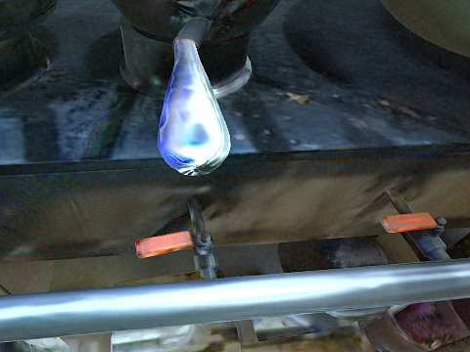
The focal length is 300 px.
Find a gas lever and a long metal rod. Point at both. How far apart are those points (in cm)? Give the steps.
Gas lever: pixel (407, 219), depth ≈ 31.4 cm
Long metal rod: pixel (409, 283), depth ≈ 29.2 cm
Gap in the image plane ≈ 5.9 cm
Depth gap = 31.4 - 29.2 = 2.2 cm
Straight-line distance = sqrt(gap in the image plane^2 + depth gap^2) = sqrt(5.9^2 + 2.2^2) = 6.3 cm
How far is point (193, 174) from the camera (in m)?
0.156
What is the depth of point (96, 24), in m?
0.513
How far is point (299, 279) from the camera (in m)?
0.289
